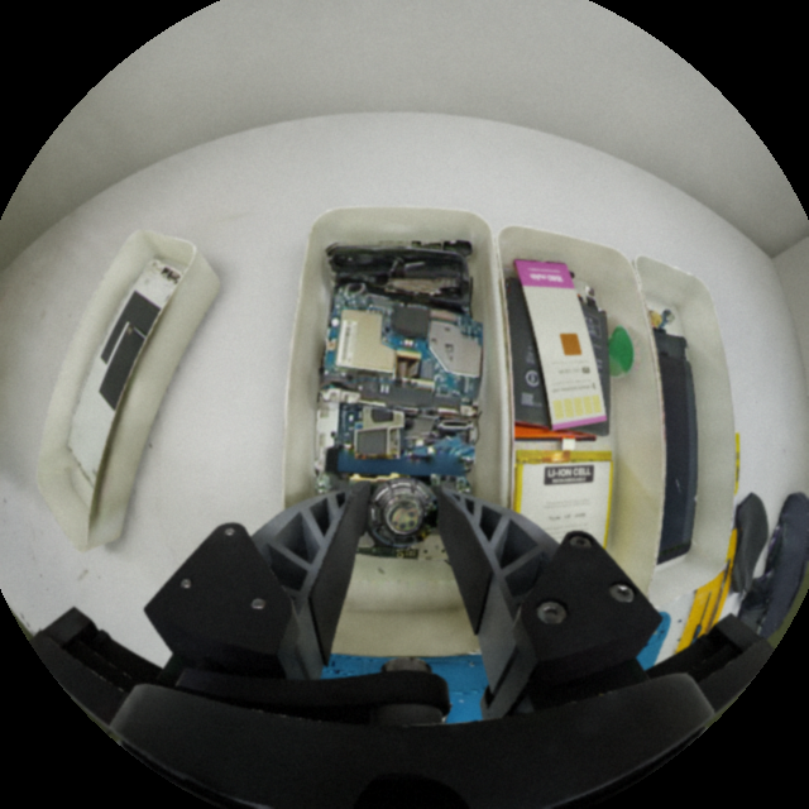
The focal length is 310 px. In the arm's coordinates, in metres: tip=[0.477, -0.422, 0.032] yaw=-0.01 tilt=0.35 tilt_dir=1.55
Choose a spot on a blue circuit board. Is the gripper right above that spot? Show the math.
Blue circuit board: at (443, 344)
Where the gripper would land: (402, 504)
Gap right in the image ~ 0.017 m
Gap up in the image ~ 0.071 m
Image right, in the arm's axes = (cos(yaw), sin(yaw)) = (cos(-0.01), sin(-0.01)) = (1.000, -0.010)
Image up, in the arm's axes = (-sin(yaw), cos(yaw)) = (0.010, 1.000)
Move = gap right * image right + gap up * image up = 0.017 * (1.000, -0.010) + 0.071 * (0.010, 1.000) = (0.018, 0.071) m
Goal = tip + move = (0.477, -0.422) + (0.018, 0.071) = (0.495, -0.351) m
Distance to move = sqrt(0.018**2 + 0.071**2) = 0.073 m
Lined up (within 0.02 m)? 0.073 >= 0.02, so no
